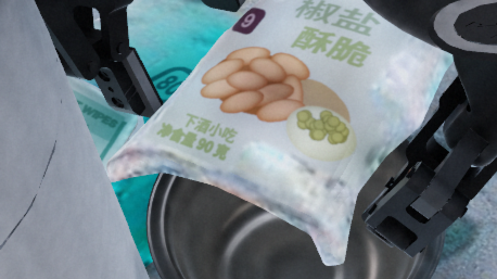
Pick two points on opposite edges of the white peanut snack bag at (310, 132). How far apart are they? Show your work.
Actual size ≈ 9.1 cm
Edges: (195, 67), (375, 169)
Size in the image = √((375 - 195)² + (169 - 67)²) = 207 px
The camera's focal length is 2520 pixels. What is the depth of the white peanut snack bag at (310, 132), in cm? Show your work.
Distance from the camera = focal length · actual size / size in the image = 2520 · 9.1 / 207 = 110.8 cm
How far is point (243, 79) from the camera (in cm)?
107.1
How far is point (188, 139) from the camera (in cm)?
106.8
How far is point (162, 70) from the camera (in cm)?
117.4
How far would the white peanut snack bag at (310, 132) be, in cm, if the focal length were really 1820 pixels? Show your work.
Distance from the camera = focal length · actual size / size in the image = 1820 · 9.1 / 207 = 80.0 cm
